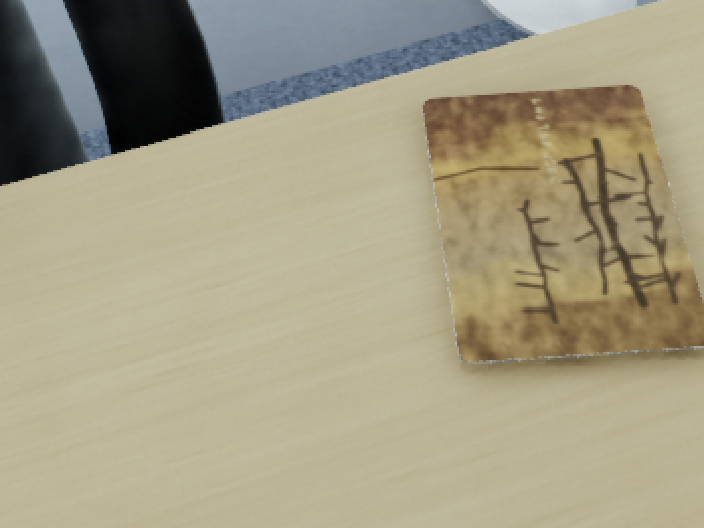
Q1. how far the brown card located at 573,181 from the point at 13,31
Don't use digits.
A1. five hundred eleven millimetres

Q2. Compare the depth of the point at 433,7 and the point at 1,219; which is closer to the camera?
A2. the point at 1,219

Q3. The brown card located at 573,181 is how far from the camera? Don't use digits.
A3. three hundred seventy-six millimetres

Q4. How distant is the point at 57,13 from the point at 435,365? Don't use digits.
A4. one thousand three hundred thirty-nine millimetres

Q5. Report the depth value at the point at 549,498. Don't use digits.
A5. three hundred seventeen millimetres

Q6. Checking: how far is the point at 57,13 from my camera right now? Don't use digits.
A6. one thousand six hundred thirteen millimetres

Q7. Distance of the point at 435,365 from the lens? Don't use digits.
A7. three hundred forty-two millimetres

Q8. Determine whether the point at 616,150 or the point at 13,31 is closer to the camera.
A8. the point at 616,150

